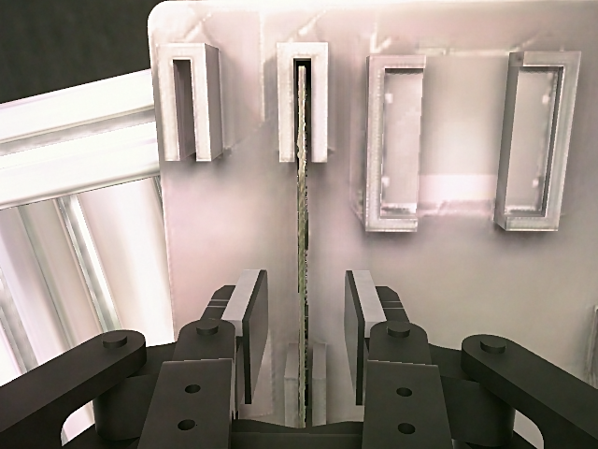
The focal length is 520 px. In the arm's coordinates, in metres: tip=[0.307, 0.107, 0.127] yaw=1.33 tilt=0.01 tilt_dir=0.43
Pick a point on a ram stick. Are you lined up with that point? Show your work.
Ram stick: pixel (302, 231)
Spot straight below the gripper: (307, 257)
Offset right in the picture ≈ -0.002 m
Offset up in the picture ≈ 0.019 m
Picture right, in the arm's axes = (cos(yaw), sin(yaw)) = (cos(1.33), sin(1.33)) = (0.238, 0.971)
Picture up, in the arm's axes = (-sin(yaw), cos(yaw)) = (-0.971, 0.238)
Move = offset right · picture right + offset up · picture up = -0.002 · (0.238, 0.971) + 0.019 · (-0.971, 0.238) = (-0.019, 0.003) m
New position = tip + move = (0.307, 0.107) + (-0.019, 0.003) = (0.288, 0.110) m
Length of the move = √((-0.019)² + 0.003²) = 0.019 m
Lined up (within 0.02 m)? 0.019 < 0.02, so yes
